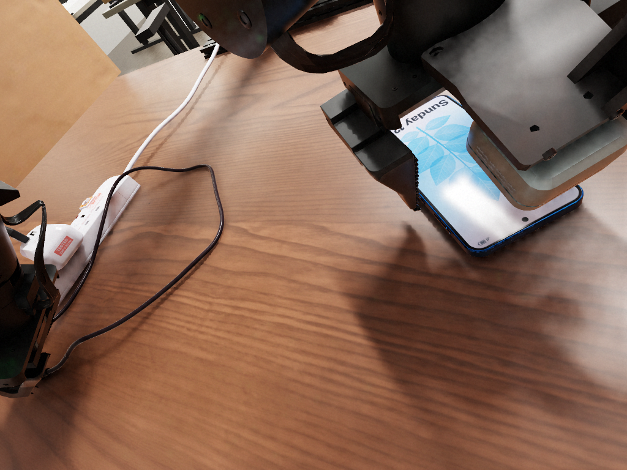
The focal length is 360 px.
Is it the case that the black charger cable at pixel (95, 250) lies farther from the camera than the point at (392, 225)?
Yes.
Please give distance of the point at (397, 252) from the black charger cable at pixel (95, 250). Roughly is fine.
0.36m.
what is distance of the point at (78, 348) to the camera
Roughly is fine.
0.35m.
